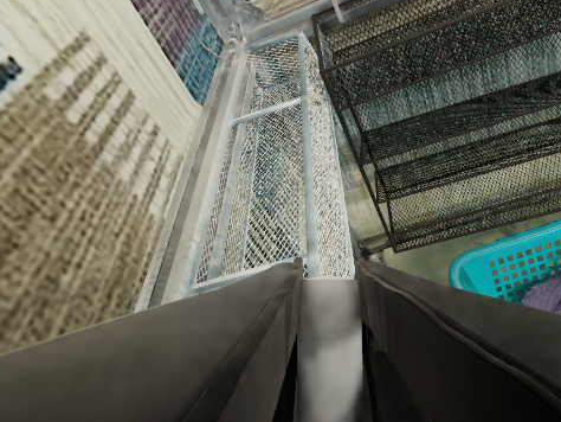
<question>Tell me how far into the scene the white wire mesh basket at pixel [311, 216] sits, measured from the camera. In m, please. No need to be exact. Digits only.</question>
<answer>0.21</answer>
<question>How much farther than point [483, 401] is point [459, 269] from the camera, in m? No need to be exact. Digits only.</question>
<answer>0.44</answer>
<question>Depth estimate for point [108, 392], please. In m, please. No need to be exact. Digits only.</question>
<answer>0.02</answer>
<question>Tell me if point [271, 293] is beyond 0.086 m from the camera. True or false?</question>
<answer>False</answer>
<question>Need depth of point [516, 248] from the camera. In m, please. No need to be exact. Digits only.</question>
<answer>0.46</answer>
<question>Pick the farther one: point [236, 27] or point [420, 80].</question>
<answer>point [236, 27]</answer>
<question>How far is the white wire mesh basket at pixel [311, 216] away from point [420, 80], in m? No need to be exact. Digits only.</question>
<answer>0.23</answer>
